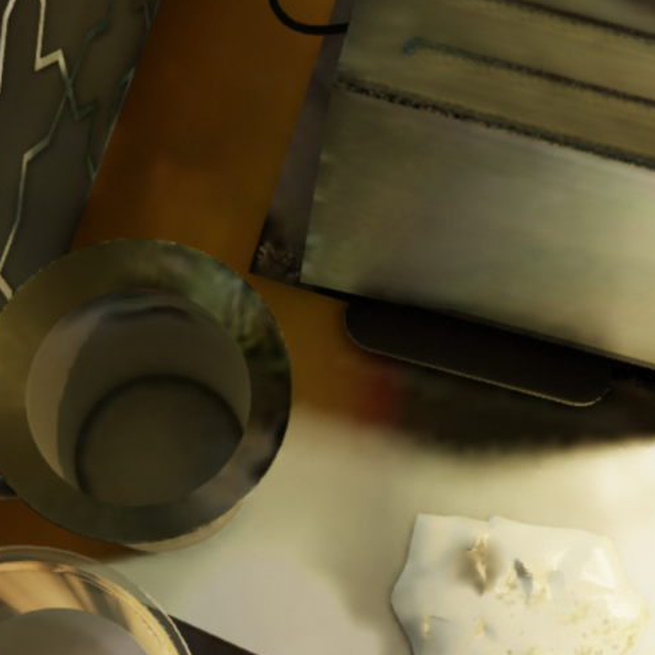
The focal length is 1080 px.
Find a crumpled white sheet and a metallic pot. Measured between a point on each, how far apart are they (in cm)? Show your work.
Crumpled white sheet: pixel (468, 619), depth: about 60.6 cm
Metallic pot: pixel (110, 350), depth: about 55.9 cm
Offset in the image plane: about 24.2 cm
Depth offset = 60.6 - 55.9 = 4.7 cm
Total distance = sqrt(offset in the image plane^2 + depth offset^2) = sqrt(24.2^2 + 4.7^2) = 24.7 cm
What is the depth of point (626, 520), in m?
0.636
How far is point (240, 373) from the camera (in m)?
0.520
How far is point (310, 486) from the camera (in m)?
0.630
